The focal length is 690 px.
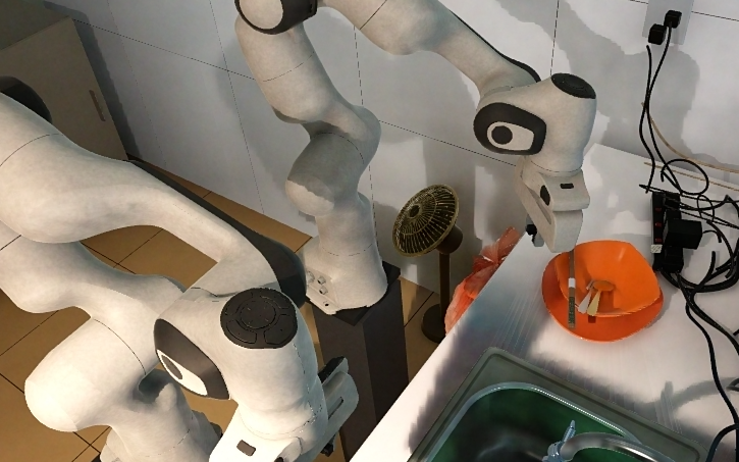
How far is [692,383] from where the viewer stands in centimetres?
122.8

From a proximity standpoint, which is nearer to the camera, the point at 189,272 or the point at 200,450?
the point at 200,450

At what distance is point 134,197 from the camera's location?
741 mm

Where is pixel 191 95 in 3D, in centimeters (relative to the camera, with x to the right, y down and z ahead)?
(-72.0, -54.7, 279.4)

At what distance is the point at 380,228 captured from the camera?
256.9cm

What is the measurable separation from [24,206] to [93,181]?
0.07 m

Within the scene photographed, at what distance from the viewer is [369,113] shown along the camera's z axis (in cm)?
127.1

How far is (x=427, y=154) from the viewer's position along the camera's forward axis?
7.146ft

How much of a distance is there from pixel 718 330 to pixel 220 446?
1017 mm

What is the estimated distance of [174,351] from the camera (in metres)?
0.67

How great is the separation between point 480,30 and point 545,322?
2.694 ft

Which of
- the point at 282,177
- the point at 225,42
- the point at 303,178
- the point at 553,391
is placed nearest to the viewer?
the point at 303,178

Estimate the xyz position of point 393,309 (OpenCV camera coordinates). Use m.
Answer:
(0.054, 0.172, 1.508)

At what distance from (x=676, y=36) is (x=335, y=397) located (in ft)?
3.81

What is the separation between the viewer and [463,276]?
8.023ft

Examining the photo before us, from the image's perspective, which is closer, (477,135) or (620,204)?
(477,135)

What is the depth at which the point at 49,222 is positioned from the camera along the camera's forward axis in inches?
27.80
